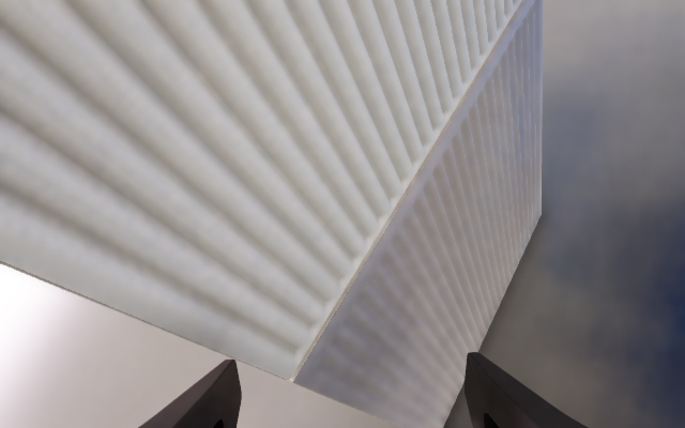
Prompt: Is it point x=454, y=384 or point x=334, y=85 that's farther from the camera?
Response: Point x=454, y=384.

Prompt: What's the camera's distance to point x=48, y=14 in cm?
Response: 3.4 cm.

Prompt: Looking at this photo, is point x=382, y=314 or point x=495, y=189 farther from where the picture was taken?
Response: Point x=495, y=189.

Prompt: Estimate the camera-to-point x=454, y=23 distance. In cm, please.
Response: 9.1 cm.

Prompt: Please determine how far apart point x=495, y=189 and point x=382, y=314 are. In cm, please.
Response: 7.9 cm.

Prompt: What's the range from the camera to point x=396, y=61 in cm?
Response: 7.8 cm.

